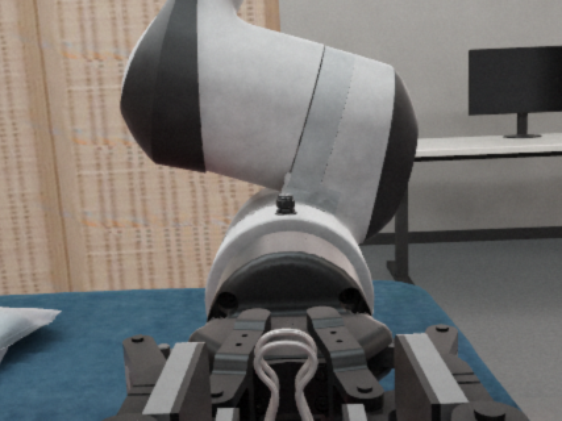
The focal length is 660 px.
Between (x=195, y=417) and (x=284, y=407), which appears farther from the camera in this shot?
(x=284, y=407)

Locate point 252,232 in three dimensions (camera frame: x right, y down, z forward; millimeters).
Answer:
(-15, 11, 335)

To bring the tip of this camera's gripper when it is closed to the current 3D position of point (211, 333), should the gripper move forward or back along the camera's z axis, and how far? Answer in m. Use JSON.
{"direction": "forward", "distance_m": 0.119}

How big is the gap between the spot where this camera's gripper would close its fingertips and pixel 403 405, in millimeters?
23

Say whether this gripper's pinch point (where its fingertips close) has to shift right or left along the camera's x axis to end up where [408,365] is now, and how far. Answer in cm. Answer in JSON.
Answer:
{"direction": "right", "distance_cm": 2.1}

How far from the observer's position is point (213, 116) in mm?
376

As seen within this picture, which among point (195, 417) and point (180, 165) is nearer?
point (195, 417)

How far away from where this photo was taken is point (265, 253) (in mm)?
294

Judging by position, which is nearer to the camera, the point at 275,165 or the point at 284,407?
the point at 284,407

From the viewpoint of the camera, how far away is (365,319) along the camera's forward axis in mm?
278

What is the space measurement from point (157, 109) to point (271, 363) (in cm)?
18.7

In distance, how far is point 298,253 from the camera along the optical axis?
290mm

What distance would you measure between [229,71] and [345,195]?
0.323 ft

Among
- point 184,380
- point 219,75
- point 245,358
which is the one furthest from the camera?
point 219,75

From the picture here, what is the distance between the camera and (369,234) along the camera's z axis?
1.333 feet

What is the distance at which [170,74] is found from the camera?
0.37 m

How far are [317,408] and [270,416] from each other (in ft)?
0.28

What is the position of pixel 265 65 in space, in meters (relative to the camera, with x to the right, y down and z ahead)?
(-0.009, -0.083, 0.377)

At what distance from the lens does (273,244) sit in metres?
0.31

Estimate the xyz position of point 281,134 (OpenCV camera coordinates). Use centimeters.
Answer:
(0.0, -4.3, 37.8)

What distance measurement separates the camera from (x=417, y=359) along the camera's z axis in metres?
0.14

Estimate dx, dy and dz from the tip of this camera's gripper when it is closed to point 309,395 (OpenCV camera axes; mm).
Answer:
(6, 27, 91)

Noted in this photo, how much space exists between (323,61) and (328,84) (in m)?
0.02

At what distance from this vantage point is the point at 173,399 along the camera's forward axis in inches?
4.80

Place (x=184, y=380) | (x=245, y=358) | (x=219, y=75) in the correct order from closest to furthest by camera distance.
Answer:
1. (x=184, y=380)
2. (x=245, y=358)
3. (x=219, y=75)

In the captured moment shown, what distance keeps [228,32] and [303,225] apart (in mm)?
128
